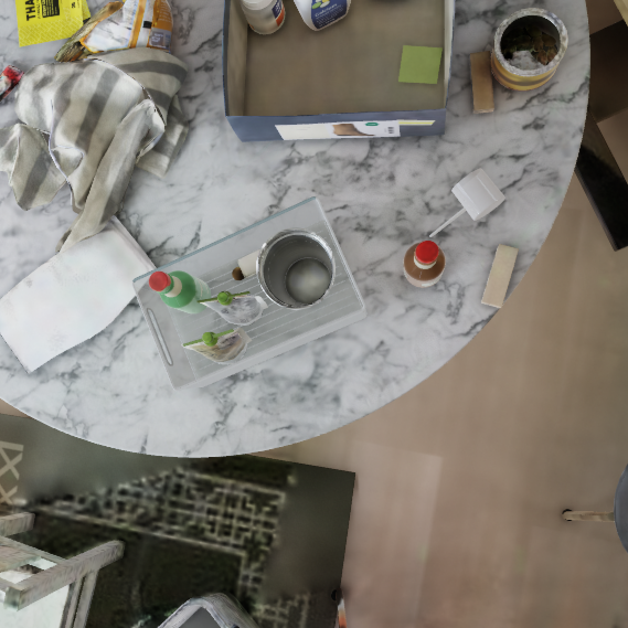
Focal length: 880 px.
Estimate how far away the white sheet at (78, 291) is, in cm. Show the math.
Real size ≈ 23.6 cm
Endpoints: (7, 345), (140, 246)
Apparent size = √((140 - 7)² + (345 - 246)²) = 166 px
Depth = focal length × real size / apparent size = 880 × 23.6 / 166 = 125.1 cm
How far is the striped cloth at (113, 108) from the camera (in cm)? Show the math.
Real size ≈ 29.4 cm
Endpoints: (13, 192), (176, 57)
Apparent size = √((176 - 13)² + (192 - 57)²) = 212 px
Depth = focal length × real size / apparent size = 880 × 29.4 / 212 = 122.0 cm
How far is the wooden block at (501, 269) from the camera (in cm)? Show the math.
Real size ≈ 7.7 cm
Endpoints: (491, 305), (508, 246)
Apparent size = √((508 - 491)² + (305 - 246)²) = 61 px
Depth = focal length × real size / apparent size = 880 × 7.7 / 61 = 111.1 cm
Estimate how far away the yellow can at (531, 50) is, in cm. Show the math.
Real size ≈ 8.4 cm
Endpoints: (495, 33), (558, 64)
Apparent size = √((558 - 495)² + (64 - 33)²) = 70 px
Depth = focal length × real size / apparent size = 880 × 8.4 / 70 = 105.6 cm
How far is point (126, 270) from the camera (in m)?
1.212
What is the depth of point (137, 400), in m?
1.209
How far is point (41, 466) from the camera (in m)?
2.016
